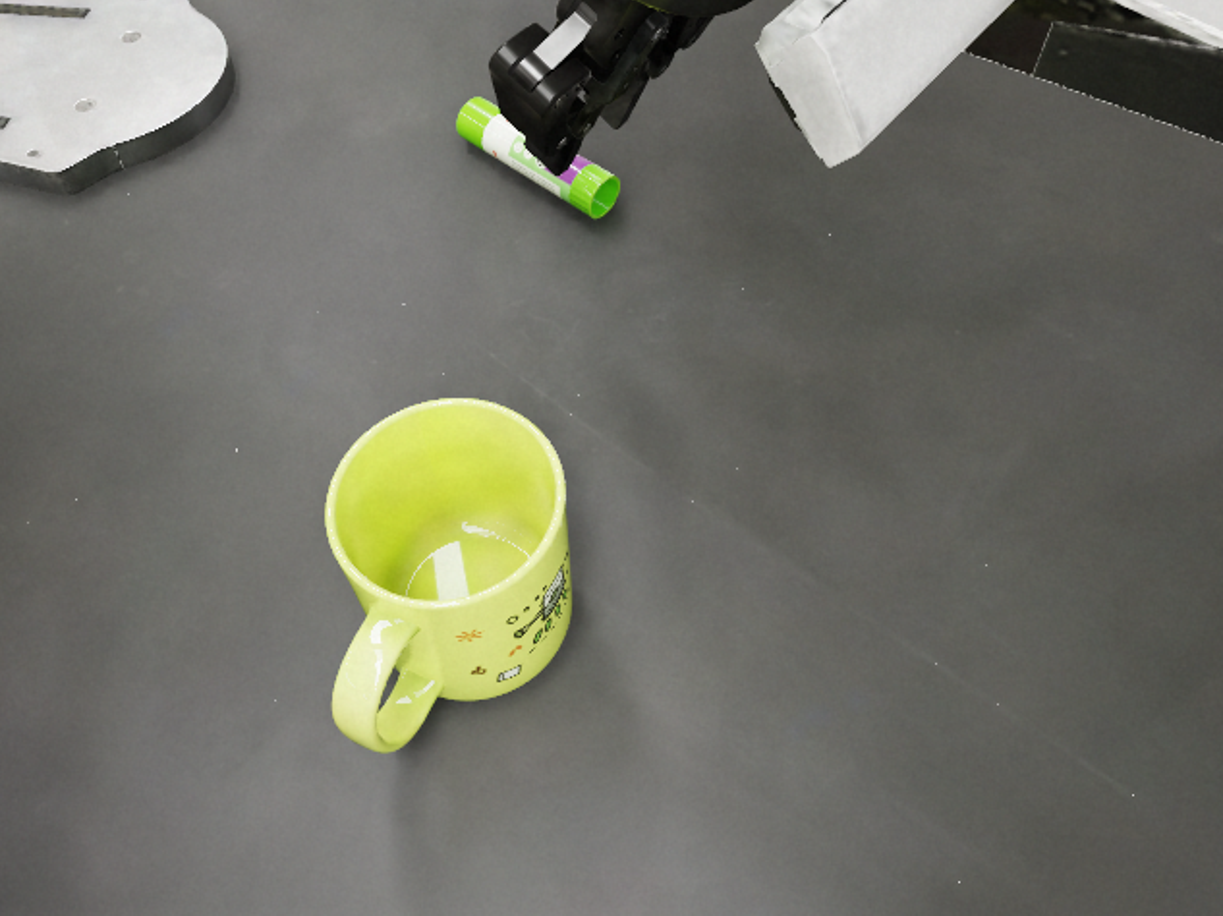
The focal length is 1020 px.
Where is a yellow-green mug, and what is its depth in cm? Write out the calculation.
Location: (478, 563)
Endpoints: (442, 400), (454, 699)
Size in the image = √((454 − 442)² + (699 − 400)²) = 299 px
Actual size ≈ 12.0 cm
Distance from the camera = focal length × actual size / size in the image = 1020 × 12.0 / 299 = 40.9 cm
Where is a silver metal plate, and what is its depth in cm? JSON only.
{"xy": [29, 60], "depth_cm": 65.1}
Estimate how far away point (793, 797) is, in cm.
39.0
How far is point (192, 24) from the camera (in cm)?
67.0
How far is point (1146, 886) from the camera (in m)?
0.368
